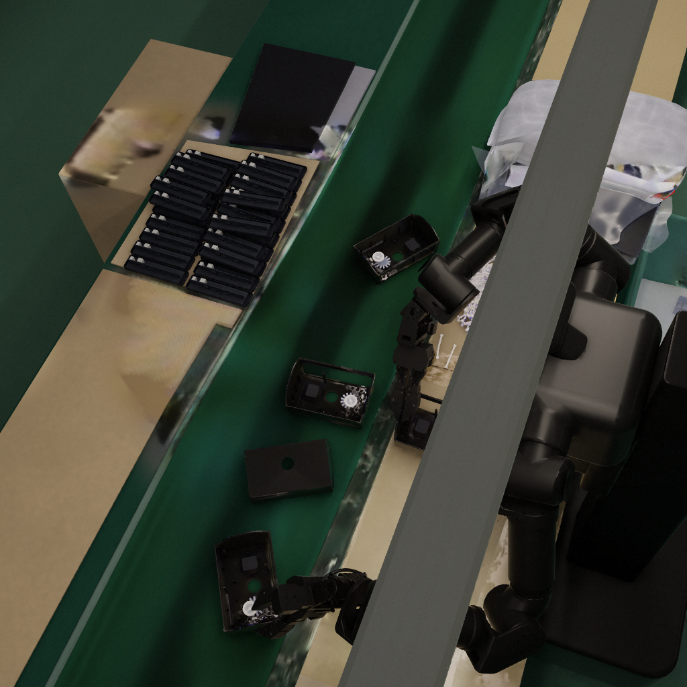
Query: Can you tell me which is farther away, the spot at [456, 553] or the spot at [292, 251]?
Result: the spot at [292, 251]
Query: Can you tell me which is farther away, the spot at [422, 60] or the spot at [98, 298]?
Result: the spot at [422, 60]
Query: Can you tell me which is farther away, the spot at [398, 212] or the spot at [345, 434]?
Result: the spot at [398, 212]
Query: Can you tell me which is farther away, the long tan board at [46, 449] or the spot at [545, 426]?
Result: the long tan board at [46, 449]
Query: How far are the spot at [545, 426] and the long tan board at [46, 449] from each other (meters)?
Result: about 1.23 metres
